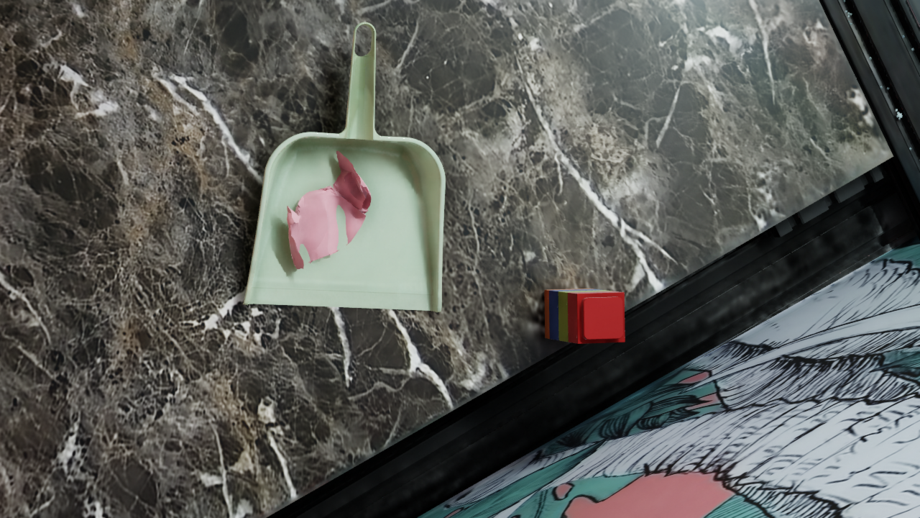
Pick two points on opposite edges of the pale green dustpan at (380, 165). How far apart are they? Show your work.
Actual size ≈ 11.5 cm
Opposite edges: (267, 162), (443, 168)
Apparent size = sqrt((443 - 267)^2 + (168 - 162)^2) = 176 px
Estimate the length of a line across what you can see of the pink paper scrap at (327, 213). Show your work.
Actual size ≈ 6.6 cm
Opposite edges: (291, 254), (360, 177)
Apparent size = sqrt((360 - 291)^2 + (254 - 177)^2) = 103 px
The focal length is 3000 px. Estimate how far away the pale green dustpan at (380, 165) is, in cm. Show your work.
Depth = focal length * actual size / apparent size = 3000 * 11.5 / 176 = 196.0 cm
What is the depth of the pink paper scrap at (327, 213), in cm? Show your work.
Depth = focal length * actual size / apparent size = 3000 * 6.6 / 103 = 192.2 cm
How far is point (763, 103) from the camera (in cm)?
200.4
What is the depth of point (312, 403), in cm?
192.3
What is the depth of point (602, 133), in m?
1.973
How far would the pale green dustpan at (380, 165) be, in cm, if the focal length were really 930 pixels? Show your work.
Depth = focal length * actual size / apparent size = 930 * 11.5 / 176 = 60.8 cm
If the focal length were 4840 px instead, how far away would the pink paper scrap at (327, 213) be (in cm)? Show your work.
Depth = focal length * actual size / apparent size = 4840 * 6.6 / 103 = 310.1 cm
